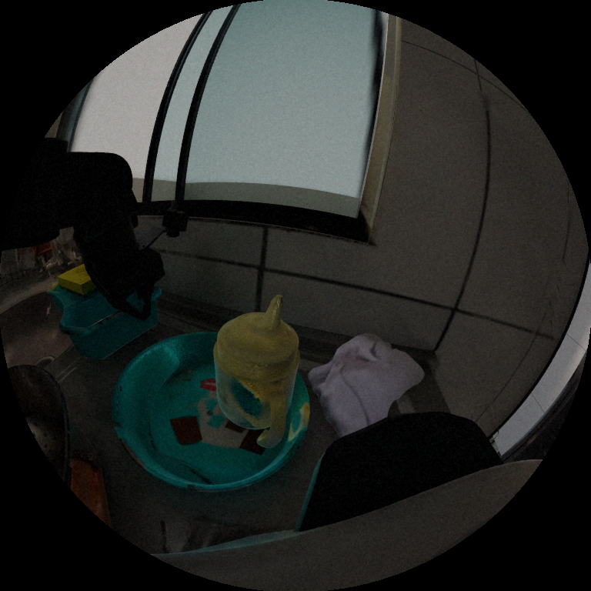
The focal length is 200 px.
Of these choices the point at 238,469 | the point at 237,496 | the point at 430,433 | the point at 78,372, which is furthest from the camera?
the point at 78,372

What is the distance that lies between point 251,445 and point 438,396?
26.7cm

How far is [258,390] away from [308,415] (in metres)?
0.060

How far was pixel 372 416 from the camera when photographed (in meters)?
0.162

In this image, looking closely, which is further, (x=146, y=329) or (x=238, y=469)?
(x=146, y=329)

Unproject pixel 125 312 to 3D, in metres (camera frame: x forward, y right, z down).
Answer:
(0.175, -0.192, 0.019)

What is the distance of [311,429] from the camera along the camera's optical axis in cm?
18.6

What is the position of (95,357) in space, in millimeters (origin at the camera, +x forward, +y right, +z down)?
(156, -246, 76)

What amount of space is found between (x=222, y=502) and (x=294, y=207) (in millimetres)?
363

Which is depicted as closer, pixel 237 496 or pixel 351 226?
pixel 237 496

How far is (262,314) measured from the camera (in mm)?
163

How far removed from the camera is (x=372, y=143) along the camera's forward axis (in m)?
0.233

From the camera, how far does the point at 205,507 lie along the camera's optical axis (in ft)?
0.289

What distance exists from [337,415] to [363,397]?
3.1 cm

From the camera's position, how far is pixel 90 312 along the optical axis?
0.610 feet

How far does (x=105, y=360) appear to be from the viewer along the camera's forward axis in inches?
7.52

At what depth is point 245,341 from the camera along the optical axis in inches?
5.23
